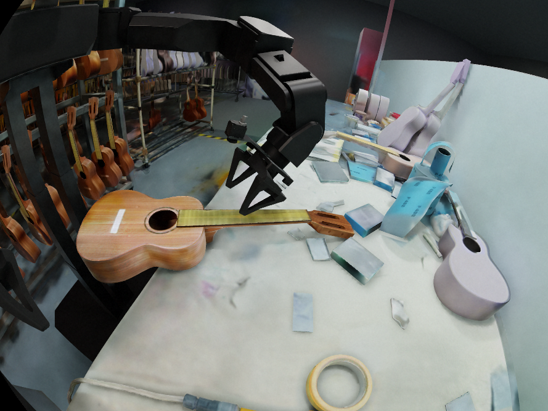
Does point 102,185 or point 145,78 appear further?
point 145,78

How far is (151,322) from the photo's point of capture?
30.6 centimetres

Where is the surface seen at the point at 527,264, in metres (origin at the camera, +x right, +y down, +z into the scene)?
(0.611, 0.147, 0.295)

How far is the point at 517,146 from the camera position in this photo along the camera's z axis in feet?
1.242

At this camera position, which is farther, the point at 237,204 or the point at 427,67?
the point at 427,67

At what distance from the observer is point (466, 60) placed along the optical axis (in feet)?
1.983

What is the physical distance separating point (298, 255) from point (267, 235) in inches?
3.27

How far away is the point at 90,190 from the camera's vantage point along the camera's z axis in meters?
1.102

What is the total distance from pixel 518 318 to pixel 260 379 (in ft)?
1.962

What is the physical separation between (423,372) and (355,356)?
0.140 metres

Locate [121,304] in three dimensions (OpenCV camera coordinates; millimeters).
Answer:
(-675, 433, 793)

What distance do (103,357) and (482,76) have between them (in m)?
1.354

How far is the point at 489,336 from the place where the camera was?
0.963 ft

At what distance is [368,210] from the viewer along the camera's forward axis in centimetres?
58.0

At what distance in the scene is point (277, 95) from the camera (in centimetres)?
34.0

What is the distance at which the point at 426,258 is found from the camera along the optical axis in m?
0.486

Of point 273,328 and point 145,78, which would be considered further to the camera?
point 145,78
